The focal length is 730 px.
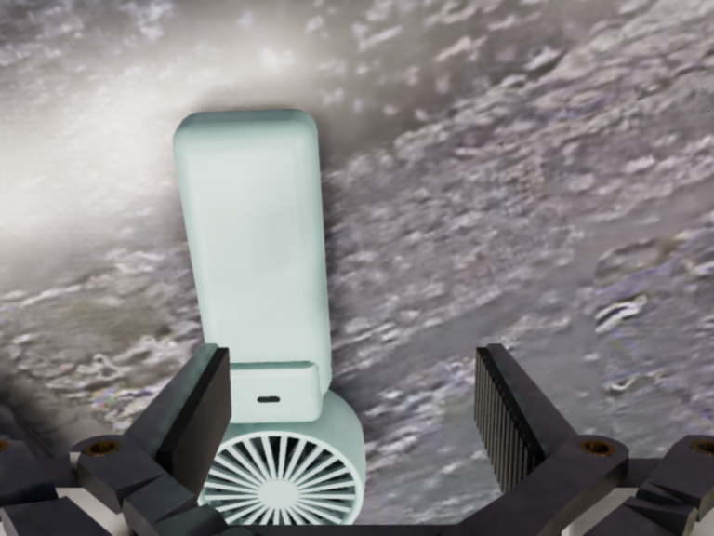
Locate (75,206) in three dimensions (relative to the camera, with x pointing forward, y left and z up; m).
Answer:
(0.256, 0.098, 0.022)

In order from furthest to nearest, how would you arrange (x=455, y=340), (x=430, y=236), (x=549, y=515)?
(x=455, y=340)
(x=430, y=236)
(x=549, y=515)

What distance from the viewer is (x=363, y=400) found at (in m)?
0.300

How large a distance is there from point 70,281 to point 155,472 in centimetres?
17.3

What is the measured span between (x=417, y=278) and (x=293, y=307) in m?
0.051

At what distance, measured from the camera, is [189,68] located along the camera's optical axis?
23.1 cm

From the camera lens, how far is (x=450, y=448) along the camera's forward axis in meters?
0.314

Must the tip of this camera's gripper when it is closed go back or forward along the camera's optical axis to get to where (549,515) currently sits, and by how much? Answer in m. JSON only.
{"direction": "back", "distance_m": 0.102}

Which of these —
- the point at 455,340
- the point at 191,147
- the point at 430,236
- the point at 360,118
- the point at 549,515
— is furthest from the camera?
the point at 455,340

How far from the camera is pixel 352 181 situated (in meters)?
0.251

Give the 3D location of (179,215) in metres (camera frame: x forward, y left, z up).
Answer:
(0.257, 0.062, 0.018)

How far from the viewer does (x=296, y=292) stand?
24.4 cm

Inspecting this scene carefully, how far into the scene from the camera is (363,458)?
0.944 feet

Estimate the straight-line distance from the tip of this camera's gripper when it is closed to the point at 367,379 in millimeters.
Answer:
89

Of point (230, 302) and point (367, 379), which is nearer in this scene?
point (230, 302)

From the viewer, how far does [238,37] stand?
0.742 feet

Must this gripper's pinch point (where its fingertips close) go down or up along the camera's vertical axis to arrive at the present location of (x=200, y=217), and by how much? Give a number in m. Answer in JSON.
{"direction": "up", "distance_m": 0.045}

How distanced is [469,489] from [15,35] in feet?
0.826

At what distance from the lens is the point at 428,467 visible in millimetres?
320

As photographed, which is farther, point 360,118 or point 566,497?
point 360,118

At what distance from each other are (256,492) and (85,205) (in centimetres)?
12.5

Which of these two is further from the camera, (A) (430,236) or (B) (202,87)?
(A) (430,236)

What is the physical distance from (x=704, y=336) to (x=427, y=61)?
0.154m

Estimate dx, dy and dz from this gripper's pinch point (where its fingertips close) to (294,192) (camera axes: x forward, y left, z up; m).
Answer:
(0.019, 0.018, 0.052)

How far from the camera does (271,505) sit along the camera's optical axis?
286 mm

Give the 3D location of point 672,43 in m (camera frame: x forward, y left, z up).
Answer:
(0.227, -0.098, 0.069)

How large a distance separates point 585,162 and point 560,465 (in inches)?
5.93
